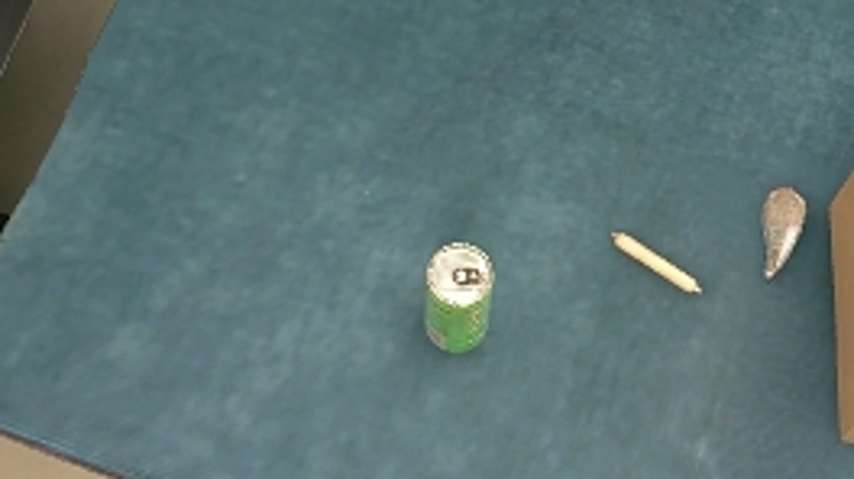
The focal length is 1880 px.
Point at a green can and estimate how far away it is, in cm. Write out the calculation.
Location: (460, 286)
Edges: (427, 295), (491, 299)
Size in pixels = sqrt((491 - 427)^2 + (299 - 295)^2) = 64 px
Physical size ≈ 5.4 cm
Depth = focal length * physical size / size in pixels = 1880 * 5.4 / 64 = 158.6 cm
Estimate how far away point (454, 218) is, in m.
1.754
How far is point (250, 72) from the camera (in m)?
1.789
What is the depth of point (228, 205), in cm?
174.9
